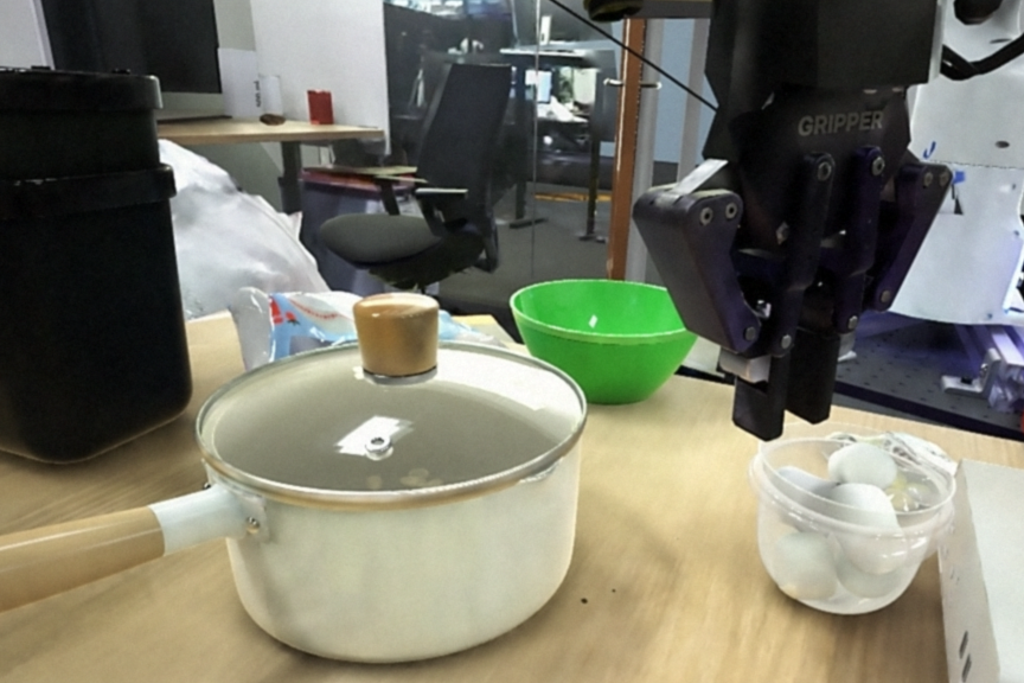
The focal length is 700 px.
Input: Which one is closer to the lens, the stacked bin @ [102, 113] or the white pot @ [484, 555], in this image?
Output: the white pot
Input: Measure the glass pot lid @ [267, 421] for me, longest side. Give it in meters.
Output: 0.171 metres
